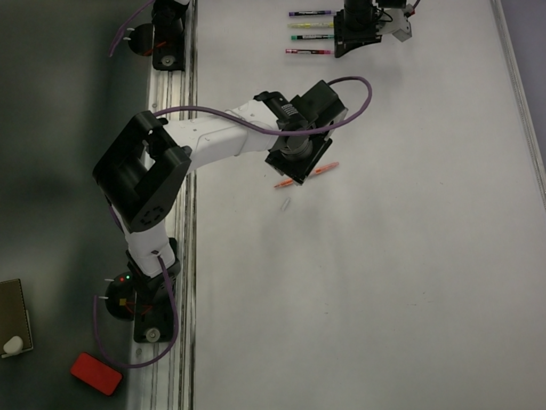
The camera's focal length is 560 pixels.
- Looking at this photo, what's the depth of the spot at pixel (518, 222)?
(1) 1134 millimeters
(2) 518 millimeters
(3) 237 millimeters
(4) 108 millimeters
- 1
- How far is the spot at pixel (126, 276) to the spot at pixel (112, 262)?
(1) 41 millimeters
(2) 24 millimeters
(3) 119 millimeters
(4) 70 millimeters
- 1
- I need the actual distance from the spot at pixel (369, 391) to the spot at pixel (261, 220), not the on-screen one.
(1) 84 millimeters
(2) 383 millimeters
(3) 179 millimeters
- 2
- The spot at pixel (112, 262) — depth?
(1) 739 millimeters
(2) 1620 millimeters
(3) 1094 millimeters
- 3
